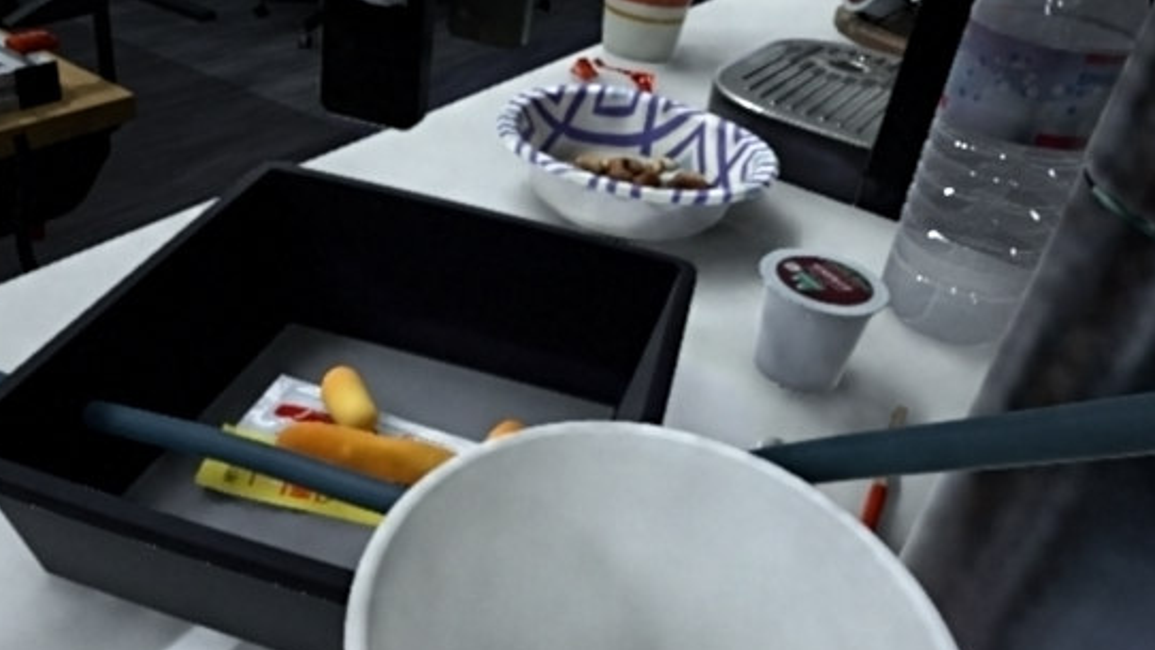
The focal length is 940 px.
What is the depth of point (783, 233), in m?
0.505
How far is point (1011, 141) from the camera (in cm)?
37.4
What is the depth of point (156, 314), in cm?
30.1
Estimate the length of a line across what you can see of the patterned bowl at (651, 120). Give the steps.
Real span: about 13.2 cm
Edges: (498, 131), (756, 195)
Span in the image = sqrt((756 - 498)^2 + (195 - 131)^2) = 266 px
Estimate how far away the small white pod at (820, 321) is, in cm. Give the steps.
Real span: about 5.8 cm
Edges: (814, 394), (827, 254)
Span in the image = sqrt((827 - 814)^2 + (394 - 254)^2) = 141 px
Depth = focal length * real span / span in the image = 940 * 5.8 / 141 = 38.7 cm
